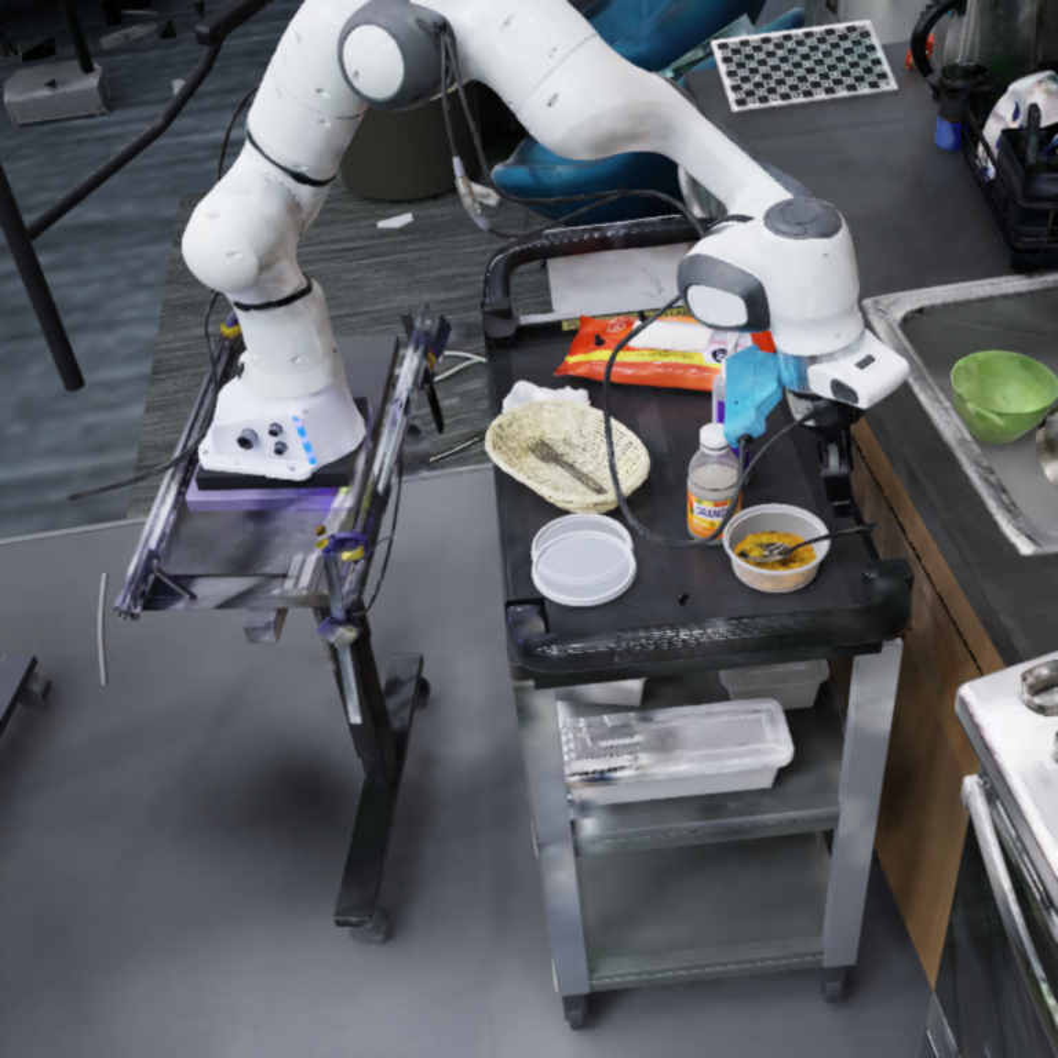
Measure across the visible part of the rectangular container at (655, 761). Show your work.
True size ≈ 11.4 cm
Opposite edges: (673, 708), (682, 796)
Apparent size = √((682 − 673)² + (796 − 708)²) = 88 px
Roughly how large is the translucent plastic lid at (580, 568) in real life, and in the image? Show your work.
True size ≈ 12.0 cm
Opposite edges: (531, 568), (636, 568)
Apparent size = 636 − 531 = 105 px
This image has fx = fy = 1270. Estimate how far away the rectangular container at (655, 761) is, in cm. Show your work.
Depth = focal length × true size / apparent size = 1270 × 11.4 / 88 = 164.5 cm
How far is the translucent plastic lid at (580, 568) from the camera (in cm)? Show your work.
Depth = focal length × true size / apparent size = 1270 × 12.0 / 105 = 145.1 cm
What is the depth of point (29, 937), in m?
2.118
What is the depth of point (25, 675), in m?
2.457
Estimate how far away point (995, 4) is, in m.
2.029
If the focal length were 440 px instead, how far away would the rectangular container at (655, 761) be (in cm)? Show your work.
Depth = focal length × true size / apparent size = 440 × 11.4 / 88 = 57.0 cm
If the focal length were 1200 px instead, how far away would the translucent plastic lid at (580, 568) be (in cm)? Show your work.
Depth = focal length × true size / apparent size = 1200 × 12.0 / 105 = 137.1 cm
